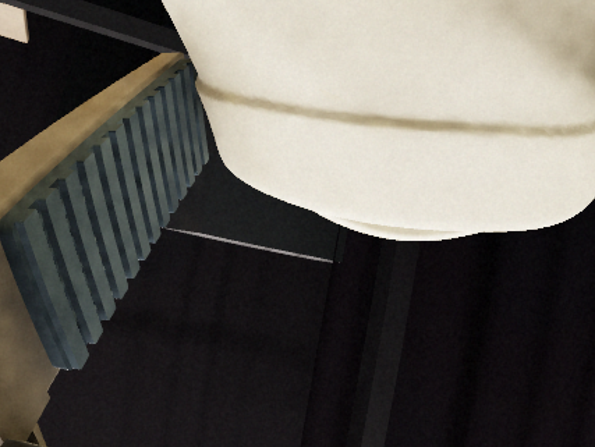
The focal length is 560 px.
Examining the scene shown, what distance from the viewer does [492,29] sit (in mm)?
54

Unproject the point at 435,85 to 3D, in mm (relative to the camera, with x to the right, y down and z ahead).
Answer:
(15, -15, 60)

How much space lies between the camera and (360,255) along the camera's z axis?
5.031ft

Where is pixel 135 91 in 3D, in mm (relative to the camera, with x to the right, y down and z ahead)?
(-23, -18, 77)

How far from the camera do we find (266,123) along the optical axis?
0.072 m

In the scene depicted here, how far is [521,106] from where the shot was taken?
2.33 inches

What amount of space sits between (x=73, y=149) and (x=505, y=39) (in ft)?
0.163

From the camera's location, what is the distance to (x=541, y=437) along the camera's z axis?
1.077m

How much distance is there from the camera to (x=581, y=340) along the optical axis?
105.8cm

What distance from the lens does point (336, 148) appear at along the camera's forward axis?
68 millimetres

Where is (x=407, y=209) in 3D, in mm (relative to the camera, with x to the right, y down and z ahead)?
(13, -2, 67)

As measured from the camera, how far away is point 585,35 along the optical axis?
0.175 ft

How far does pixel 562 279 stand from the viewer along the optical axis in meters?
1.115
